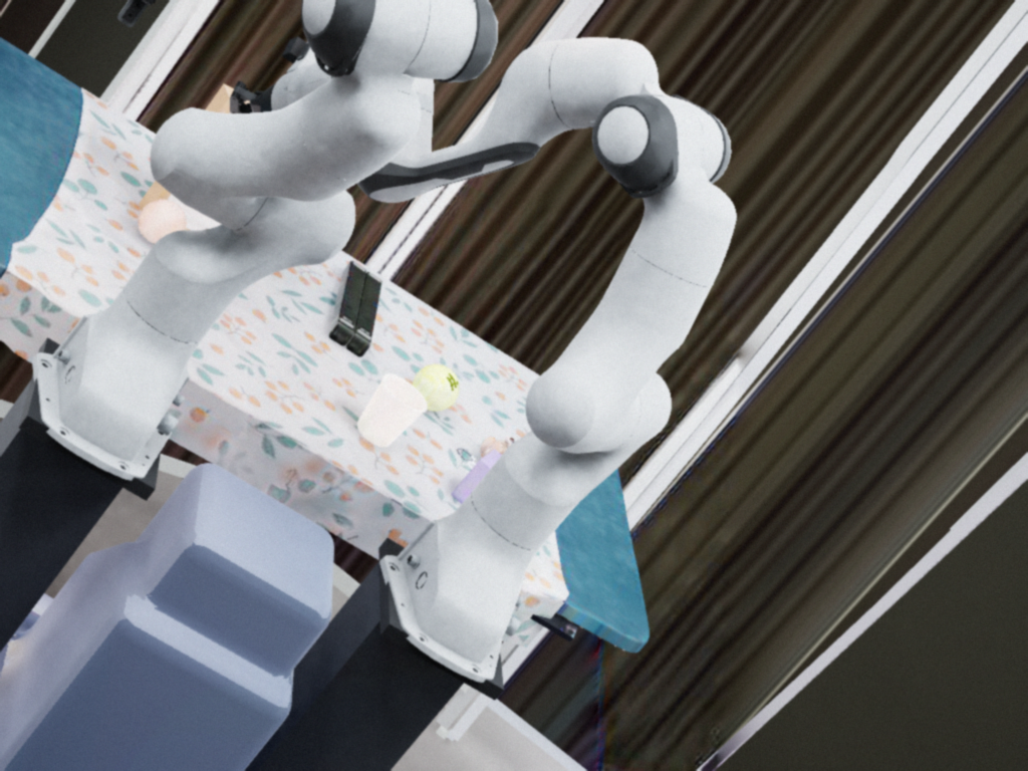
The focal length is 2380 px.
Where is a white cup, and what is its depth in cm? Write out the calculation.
Position in the image: (394, 394)
Endpoints: (362, 435), (412, 385)
Span in pixels = sqrt((412 - 362)^2 + (435 - 385)^2) = 71 px
Actual span: about 10.2 cm
Distance = focal length * actual span / span in pixels = 2380 * 10.2 / 71 = 341.9 cm
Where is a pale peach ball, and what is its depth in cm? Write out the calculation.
Position in the image: (170, 216)
Endpoints: (139, 228), (182, 209)
Span in pixels = sqrt((182 - 139)^2 + (228 - 209)^2) = 47 px
Actual span: about 6.6 cm
Distance = focal length * actual span / span in pixels = 2380 * 6.6 / 47 = 334.2 cm
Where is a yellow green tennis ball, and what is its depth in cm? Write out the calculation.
Position in the image: (441, 377)
Endpoints: (425, 366), (450, 406)
Span in pixels = sqrt((450 - 425)^2 + (406 - 366)^2) = 47 px
Actual span: about 6.9 cm
Distance = focal length * actual span / span in pixels = 2380 * 6.9 / 47 = 349.4 cm
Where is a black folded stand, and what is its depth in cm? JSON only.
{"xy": [355, 334], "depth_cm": 346.9}
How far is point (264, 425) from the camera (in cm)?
311.1
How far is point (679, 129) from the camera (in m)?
2.782
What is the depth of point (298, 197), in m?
2.623
